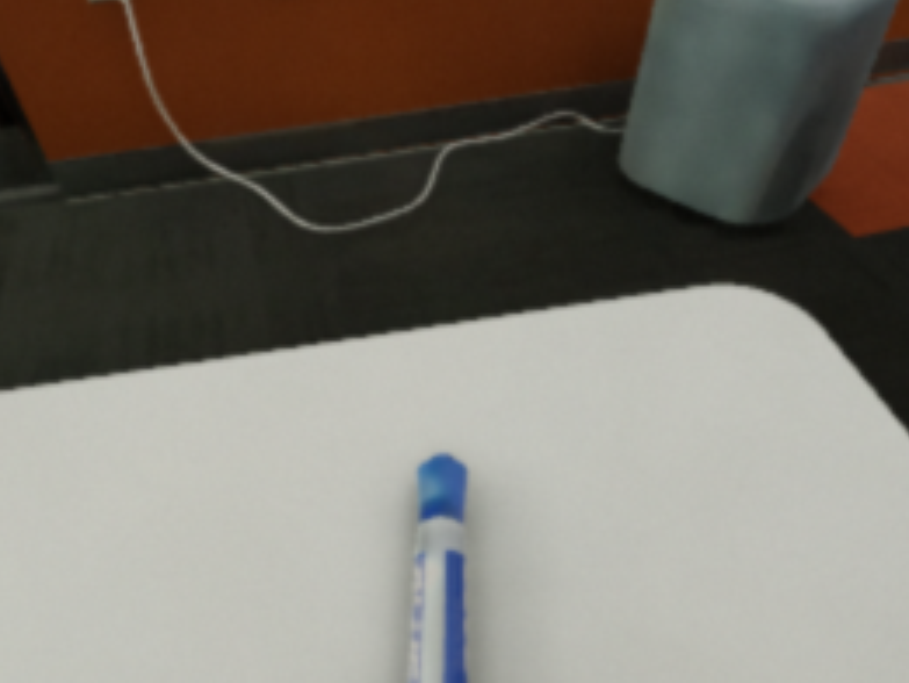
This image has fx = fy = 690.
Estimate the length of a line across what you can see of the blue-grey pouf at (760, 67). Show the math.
True size ≈ 44.5 cm
Edge pixels: (648, 24), (856, 105)
Size in pixels = sqrt((856 - 648)^2 + (105 - 24)^2) = 223 px
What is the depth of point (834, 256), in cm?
139.2
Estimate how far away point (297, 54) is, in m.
1.452
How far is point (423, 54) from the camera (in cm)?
153.1
